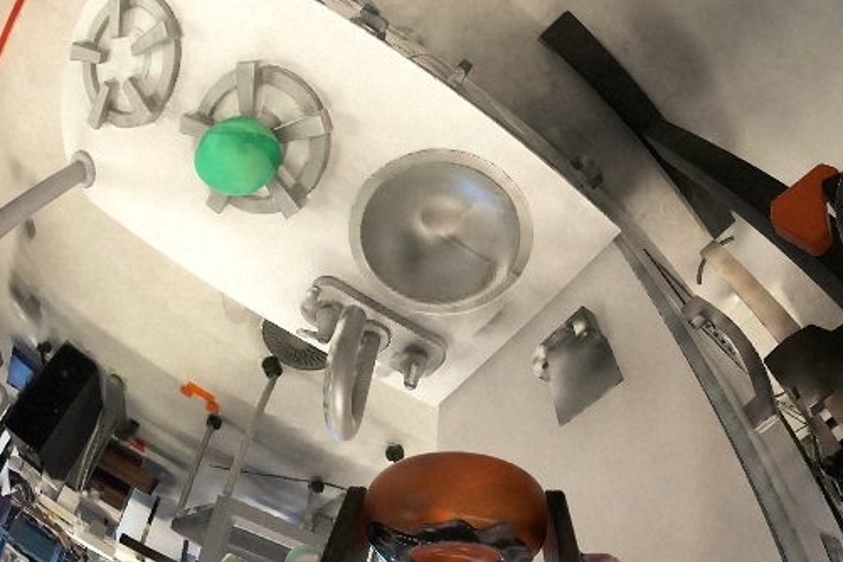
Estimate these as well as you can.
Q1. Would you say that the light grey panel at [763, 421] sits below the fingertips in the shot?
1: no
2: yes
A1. 1

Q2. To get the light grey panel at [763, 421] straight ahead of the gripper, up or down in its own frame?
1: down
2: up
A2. 1

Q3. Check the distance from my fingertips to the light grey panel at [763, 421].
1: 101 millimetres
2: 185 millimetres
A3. 2

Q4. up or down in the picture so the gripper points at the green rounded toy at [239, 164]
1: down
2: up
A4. 2

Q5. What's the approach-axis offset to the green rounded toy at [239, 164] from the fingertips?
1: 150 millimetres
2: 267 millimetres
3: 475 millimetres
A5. 1

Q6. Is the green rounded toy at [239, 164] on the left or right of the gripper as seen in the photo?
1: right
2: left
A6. 2

